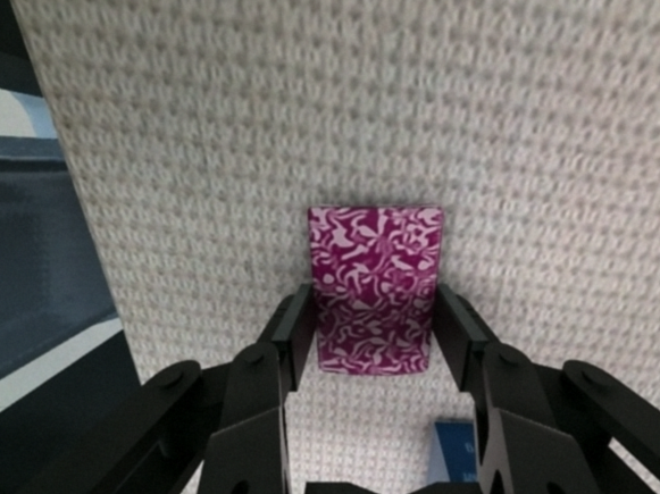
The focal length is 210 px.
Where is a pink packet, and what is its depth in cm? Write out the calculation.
Position in the image: (365, 257)
Opposite edges: (313, 290), (434, 290)
Apparent span = 434 - 313 = 121 px
Physical span ≈ 5.5 cm
Depth = focal length · physical span / apparent span = 210 · 5.5 / 121 = 9.5 cm
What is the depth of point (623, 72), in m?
0.085
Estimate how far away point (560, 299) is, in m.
0.114
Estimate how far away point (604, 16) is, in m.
0.080
